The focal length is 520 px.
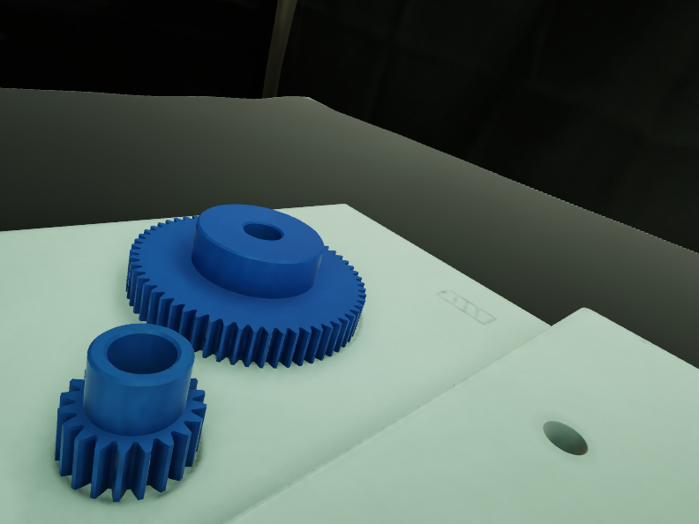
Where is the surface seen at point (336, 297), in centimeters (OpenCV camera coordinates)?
(-0.3, 0.9, 13.8)

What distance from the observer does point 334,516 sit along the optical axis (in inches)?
2.90

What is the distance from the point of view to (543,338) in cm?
14.1

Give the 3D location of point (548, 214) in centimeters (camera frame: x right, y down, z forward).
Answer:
(13.8, -3.3, 36.1)

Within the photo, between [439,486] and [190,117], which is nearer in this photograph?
[439,486]

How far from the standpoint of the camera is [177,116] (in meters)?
0.313

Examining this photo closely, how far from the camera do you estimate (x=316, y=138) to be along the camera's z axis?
1.230 feet

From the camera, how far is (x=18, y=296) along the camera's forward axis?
119 mm

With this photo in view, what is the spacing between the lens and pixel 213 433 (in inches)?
3.89

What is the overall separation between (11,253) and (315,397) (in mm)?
85

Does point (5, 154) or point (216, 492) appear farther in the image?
point (5, 154)

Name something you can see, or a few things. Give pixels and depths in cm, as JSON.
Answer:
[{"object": "small blue gear", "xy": [154, 393], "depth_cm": 7.8}]

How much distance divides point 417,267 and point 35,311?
124 millimetres

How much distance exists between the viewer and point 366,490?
0.260 ft

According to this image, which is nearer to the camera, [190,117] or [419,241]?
[419,241]

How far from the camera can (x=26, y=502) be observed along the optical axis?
0.078m

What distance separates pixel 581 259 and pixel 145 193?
0.744 ft

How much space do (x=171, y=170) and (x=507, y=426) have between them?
190 millimetres
